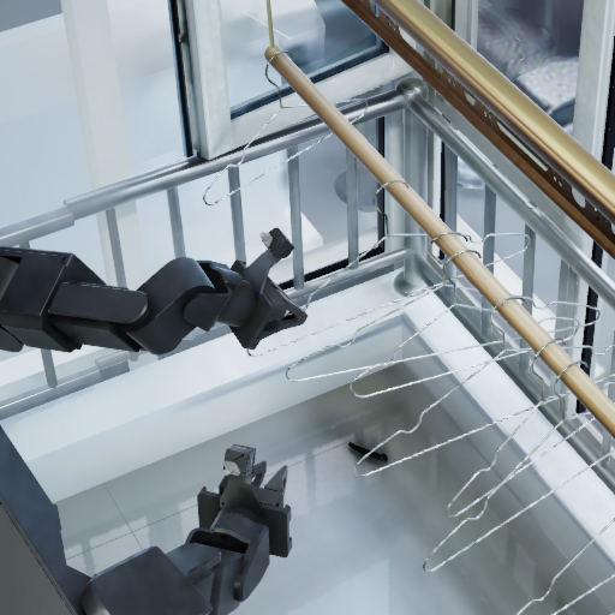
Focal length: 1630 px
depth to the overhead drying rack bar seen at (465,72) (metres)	1.69
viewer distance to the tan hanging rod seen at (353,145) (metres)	2.06
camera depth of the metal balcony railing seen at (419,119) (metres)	3.06
